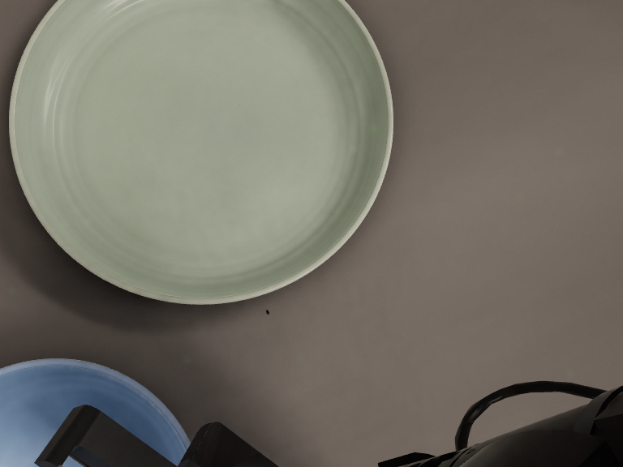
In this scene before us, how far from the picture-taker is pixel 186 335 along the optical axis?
13.75 inches

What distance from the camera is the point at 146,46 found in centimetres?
37.0

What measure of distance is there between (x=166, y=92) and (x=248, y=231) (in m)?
0.090

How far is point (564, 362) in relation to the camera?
36.7 cm

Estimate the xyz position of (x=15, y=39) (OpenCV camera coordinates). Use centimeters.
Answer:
(-16.7, -11.0, 36.8)

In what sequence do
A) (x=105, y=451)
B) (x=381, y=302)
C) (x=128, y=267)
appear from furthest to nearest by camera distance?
(x=381, y=302) > (x=128, y=267) > (x=105, y=451)

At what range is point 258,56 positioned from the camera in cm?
37.5

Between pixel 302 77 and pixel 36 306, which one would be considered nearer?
pixel 36 306

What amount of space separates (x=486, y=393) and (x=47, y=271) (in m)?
0.242

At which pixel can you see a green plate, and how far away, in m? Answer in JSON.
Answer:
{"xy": [271, 147], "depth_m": 0.367}

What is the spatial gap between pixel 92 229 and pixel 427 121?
0.195m

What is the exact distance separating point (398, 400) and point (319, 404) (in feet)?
0.139

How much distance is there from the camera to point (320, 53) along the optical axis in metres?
0.378

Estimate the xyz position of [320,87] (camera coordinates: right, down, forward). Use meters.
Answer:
(0.005, -0.082, 0.376)

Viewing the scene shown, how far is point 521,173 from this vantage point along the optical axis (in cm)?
38.4

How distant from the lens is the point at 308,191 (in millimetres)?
364

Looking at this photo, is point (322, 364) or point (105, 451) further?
point (322, 364)

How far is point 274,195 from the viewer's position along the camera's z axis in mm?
362
